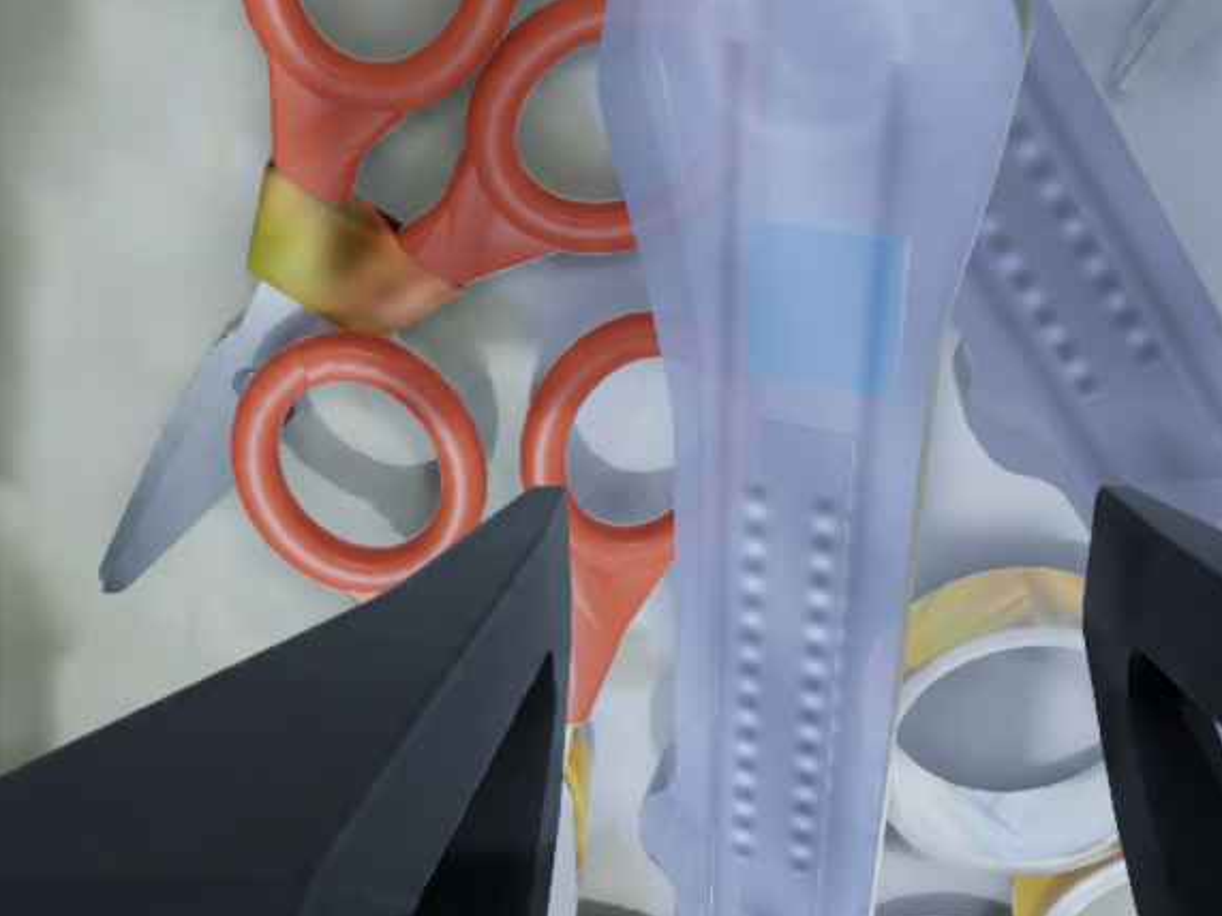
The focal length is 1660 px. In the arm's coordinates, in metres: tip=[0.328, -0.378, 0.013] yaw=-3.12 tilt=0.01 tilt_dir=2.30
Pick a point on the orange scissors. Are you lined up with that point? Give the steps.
Orange scissors: at (347, 279)
Spot straight below the gripper: (819, 464)
Offset right in the picture: about -0.046 m
Offset up in the picture: about 0.009 m
Picture right, in the arm's axes = (cos(yaw), sin(yaw)) = (cos(-3.12), sin(-3.12)) = (-1.000, -0.022)
Picture up, in the arm's axes = (-sin(yaw), cos(yaw)) = (0.022, -1.000)
Move = offset right * picture right + offset up * picture up = -0.046 * (-1.000, -0.022) + 0.009 * (0.022, -1.000) = (0.046, -0.008) m
New position = tip + move = (0.328, -0.378) + (0.046, -0.008) = (0.374, -0.386) m
Distance to move = sqrt(0.046^2 + (-0.008)^2) = 0.047 m
Lined up (within 0.02 m)? 0.047 >= 0.02, so no
